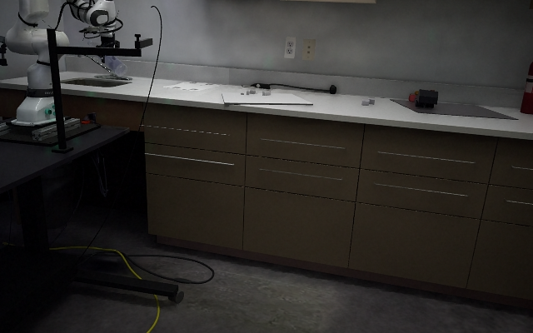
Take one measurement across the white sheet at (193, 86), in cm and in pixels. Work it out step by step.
Real size ≈ 31.0 cm
Opposite edges: (165, 86), (219, 86)
Size in the image = 219 - 165 = 54 px
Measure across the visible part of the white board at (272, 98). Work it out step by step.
Real size ≈ 41.1 cm
Opposite edges: (223, 98), (303, 99)
Size in the image = √((303 - 223)² + (99 - 98)²) = 80 px
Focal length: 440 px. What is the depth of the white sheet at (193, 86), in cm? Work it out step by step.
Distance = focal length · real size / size in the image = 440 · 31.0 / 54 = 252.6 cm
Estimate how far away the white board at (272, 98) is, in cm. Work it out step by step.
Distance = focal length · real size / size in the image = 440 · 41.1 / 80 = 226.1 cm
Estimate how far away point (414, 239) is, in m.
2.066
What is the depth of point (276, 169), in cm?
214.0
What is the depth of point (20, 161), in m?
1.599
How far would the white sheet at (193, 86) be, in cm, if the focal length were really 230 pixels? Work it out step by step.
Distance = focal length · real size / size in the image = 230 · 31.0 / 54 = 132.0 cm
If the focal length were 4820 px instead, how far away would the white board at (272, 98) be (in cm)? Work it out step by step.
Distance = focal length · real size / size in the image = 4820 · 41.1 / 80 = 2476.3 cm
